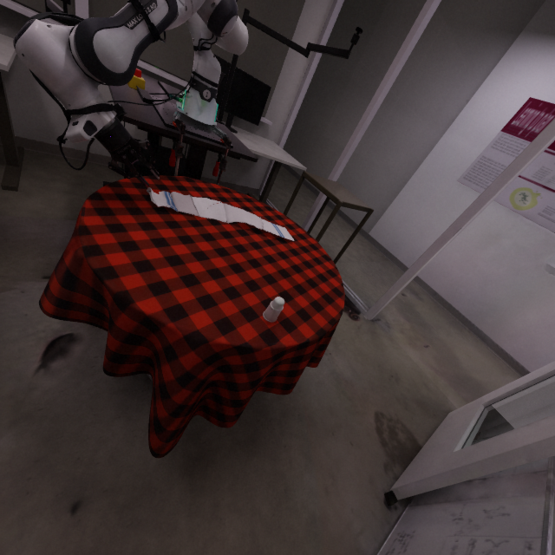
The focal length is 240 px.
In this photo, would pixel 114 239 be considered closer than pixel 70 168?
Yes

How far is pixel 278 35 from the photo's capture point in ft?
4.04

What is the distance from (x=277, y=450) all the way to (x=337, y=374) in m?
0.65

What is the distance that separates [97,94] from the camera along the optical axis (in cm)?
55.2

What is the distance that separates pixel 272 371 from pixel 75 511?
2.462 ft

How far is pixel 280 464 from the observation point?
106.3 cm

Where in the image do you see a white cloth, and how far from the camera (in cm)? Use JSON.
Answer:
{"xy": [179, 201], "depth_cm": 86.9}

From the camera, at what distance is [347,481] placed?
44.33 inches

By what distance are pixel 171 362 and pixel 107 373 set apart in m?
0.21

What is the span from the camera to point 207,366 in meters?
0.57

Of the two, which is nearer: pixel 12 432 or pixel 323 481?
pixel 12 432

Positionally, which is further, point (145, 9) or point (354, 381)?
point (354, 381)

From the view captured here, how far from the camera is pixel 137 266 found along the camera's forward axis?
0.58 metres

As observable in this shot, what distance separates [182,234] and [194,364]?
0.41 metres

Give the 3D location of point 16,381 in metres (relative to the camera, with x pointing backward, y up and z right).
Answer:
(-0.897, -0.394, -0.984)

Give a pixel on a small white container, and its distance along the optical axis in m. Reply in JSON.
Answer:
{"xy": [278, 304], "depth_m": 0.598}

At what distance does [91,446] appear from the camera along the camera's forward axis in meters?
0.85

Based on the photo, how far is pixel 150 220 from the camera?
28.99 inches

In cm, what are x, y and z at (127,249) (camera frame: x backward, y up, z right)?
(-60.9, 7.2, -38.6)
